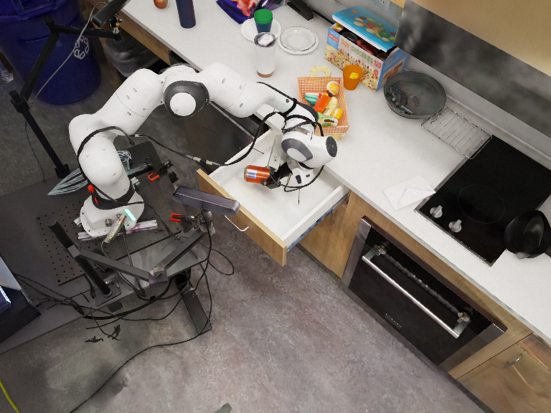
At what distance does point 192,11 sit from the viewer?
202.8 centimetres

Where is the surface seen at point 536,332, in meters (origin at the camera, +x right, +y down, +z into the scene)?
(0.782, 0.377, 1.394)

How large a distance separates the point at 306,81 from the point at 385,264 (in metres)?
0.78

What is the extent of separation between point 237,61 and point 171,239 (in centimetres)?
82.2

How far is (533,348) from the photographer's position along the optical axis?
1490 millimetres

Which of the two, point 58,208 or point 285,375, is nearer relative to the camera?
point 58,208

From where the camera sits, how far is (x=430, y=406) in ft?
6.79

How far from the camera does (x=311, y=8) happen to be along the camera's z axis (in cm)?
213.3

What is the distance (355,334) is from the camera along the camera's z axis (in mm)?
2237

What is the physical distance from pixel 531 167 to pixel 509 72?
2.656ft

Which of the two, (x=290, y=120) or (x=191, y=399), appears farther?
(x=191, y=399)

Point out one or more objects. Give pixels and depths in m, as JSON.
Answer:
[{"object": "orange-red soda can", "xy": [260, 171], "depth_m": 1.711}, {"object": "dark gray round dish", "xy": [414, 86], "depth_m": 1.899}, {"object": "oven door", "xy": [386, 289], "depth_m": 1.935}, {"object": "dark blue bottle", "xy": [185, 17], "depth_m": 2.031}, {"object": "white tumbler", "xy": [267, 59], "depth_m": 1.830}]

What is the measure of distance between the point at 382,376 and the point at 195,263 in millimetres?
1095

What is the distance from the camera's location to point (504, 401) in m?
1.84

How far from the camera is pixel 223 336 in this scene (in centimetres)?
222.6

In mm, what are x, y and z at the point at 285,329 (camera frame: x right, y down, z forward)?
(47, 594, 2247)

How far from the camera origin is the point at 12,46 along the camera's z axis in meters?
2.57
